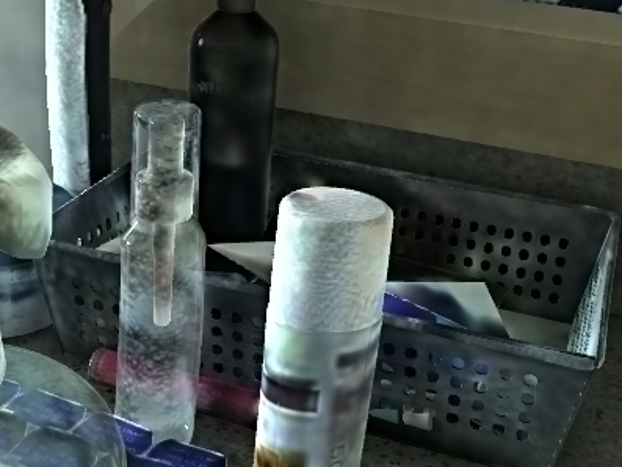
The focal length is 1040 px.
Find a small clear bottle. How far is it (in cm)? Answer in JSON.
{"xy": [168, 287], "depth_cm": 35.4}
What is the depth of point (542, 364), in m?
0.364
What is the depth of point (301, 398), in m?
0.315
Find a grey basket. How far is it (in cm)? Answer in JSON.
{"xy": [555, 356], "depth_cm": 35.7}
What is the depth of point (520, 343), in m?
0.361
